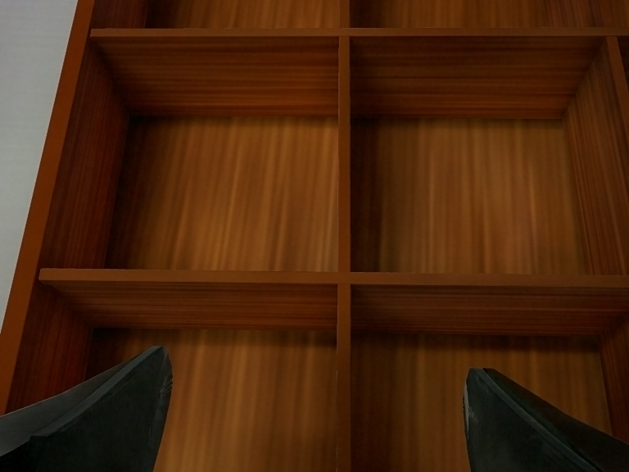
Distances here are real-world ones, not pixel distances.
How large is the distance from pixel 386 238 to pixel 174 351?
8.2 centimetres

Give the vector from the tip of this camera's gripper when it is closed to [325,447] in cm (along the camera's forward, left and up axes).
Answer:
(5.8, -0.3, -3.8)

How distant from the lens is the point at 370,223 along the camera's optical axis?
9.12 inches

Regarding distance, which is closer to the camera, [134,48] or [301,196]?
[134,48]

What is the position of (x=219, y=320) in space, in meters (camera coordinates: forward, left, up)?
(0.205, 0.030, -0.027)

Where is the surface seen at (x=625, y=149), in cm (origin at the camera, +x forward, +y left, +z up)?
(19.0, -9.1, 2.5)

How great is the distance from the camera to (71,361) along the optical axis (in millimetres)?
200

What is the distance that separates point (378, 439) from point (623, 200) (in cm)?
10.2

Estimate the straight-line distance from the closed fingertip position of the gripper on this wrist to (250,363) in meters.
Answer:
0.075

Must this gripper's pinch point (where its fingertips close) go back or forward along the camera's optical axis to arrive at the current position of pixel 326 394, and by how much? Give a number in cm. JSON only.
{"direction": "forward", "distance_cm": 6.5}

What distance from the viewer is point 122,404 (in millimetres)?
117

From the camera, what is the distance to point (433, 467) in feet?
0.645

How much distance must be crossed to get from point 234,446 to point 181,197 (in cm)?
9.1

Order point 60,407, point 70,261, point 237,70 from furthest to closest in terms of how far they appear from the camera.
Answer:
1. point 237,70
2. point 70,261
3. point 60,407

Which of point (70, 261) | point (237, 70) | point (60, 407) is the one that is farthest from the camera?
point (237, 70)

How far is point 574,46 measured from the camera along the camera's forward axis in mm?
210

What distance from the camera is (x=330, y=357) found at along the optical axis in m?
0.212

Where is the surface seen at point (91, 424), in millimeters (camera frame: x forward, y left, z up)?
(103, 35, -30)

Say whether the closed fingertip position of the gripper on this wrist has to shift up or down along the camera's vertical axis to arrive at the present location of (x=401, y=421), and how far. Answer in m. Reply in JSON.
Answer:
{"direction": "down", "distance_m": 0.031}

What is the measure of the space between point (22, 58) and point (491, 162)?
0.640ft

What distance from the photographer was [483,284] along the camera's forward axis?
0.171 meters

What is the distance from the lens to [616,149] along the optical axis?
7.74 inches

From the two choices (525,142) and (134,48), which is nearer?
(134,48)

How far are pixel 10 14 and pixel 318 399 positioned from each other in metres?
0.212

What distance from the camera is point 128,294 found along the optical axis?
0.185 m

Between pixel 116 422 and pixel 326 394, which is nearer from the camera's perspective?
pixel 116 422

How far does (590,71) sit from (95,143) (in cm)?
16.8
